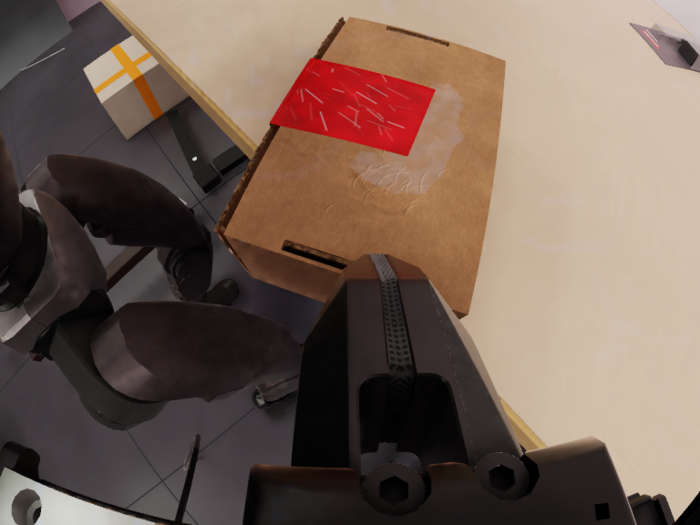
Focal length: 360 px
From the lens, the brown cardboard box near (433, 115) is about 15.3 centimeters away.
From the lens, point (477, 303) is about 18.4 centimeters away.
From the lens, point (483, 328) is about 17.9 centimeters away.
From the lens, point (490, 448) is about 4.3 centimeters away.
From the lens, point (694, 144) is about 24.7 centimeters away.
